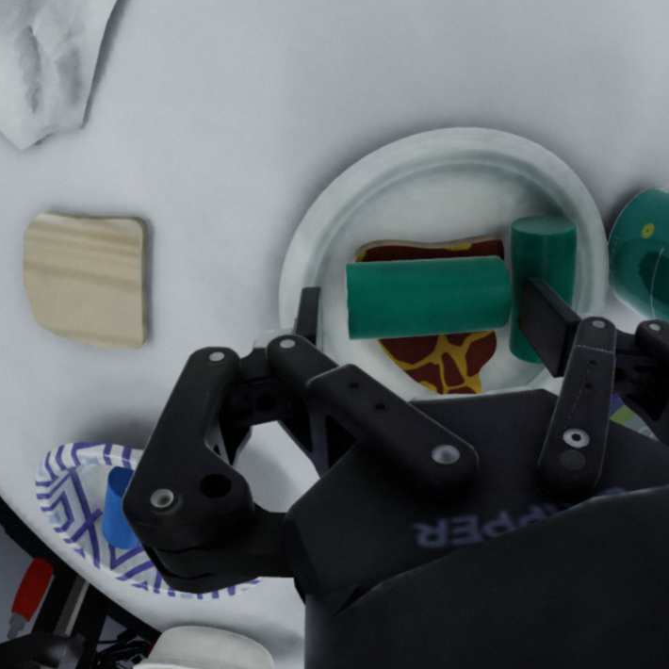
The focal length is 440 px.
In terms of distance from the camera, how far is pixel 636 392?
11.5cm

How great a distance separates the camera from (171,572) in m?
0.078

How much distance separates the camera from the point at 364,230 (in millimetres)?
180

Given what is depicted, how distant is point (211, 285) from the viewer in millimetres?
194

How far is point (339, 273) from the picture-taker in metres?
0.189

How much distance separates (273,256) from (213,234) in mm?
28

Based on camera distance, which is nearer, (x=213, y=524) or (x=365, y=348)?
(x=213, y=524)

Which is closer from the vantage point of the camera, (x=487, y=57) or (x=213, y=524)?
(x=213, y=524)

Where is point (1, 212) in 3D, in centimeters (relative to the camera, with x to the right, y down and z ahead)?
(-17.1, -5.1, 17.5)

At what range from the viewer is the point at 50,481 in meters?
0.215

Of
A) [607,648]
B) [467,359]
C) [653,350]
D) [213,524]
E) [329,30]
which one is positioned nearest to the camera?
[607,648]

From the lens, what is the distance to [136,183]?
0.560 feet

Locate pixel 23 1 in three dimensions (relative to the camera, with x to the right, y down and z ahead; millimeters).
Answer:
(-138, -130, 115)

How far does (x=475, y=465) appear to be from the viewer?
0.071m

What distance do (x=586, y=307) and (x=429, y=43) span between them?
0.459 feet

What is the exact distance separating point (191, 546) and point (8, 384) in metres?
0.236

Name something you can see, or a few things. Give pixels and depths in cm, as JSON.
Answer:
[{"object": "white bowl", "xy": [197, 663], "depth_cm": 31.3}, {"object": "white napkin", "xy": [4, 57], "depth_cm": 12.1}, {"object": "green cylinder", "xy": [432, 293], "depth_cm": 15.2}, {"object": "tan bread slice toy", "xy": [89, 259], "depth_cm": 18.0}]

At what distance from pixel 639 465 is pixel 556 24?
6.88 inches
